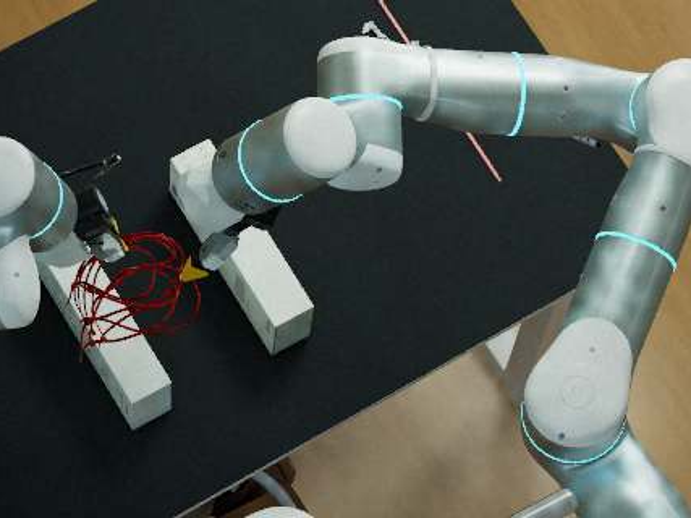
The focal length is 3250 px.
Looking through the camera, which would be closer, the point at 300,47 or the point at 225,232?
the point at 225,232

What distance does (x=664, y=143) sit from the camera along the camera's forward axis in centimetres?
388.0

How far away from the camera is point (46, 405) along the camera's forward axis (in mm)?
4349

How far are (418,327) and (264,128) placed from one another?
722 millimetres

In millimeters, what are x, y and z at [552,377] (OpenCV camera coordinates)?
(242, 139, 3793)

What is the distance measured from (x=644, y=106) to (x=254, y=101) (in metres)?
0.793

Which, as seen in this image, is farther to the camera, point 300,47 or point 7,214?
point 300,47

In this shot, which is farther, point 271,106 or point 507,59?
point 271,106

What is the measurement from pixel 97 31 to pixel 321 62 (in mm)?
738

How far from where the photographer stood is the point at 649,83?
3907 mm

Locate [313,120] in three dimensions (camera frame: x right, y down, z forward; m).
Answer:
(-0.037, -0.159, 3.740)

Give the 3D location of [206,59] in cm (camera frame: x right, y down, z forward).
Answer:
(-19.5, -28.0, 455.3)

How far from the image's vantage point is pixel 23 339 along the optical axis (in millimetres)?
4381

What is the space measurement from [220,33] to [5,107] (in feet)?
1.056

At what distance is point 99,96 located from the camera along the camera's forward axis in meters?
4.521

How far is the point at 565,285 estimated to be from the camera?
4.465 meters

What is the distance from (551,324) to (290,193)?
111.7 cm

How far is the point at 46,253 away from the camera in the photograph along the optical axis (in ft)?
13.035

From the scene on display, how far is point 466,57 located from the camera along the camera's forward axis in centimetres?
391.4

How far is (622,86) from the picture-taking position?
3965 mm

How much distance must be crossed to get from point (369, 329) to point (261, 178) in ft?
2.197
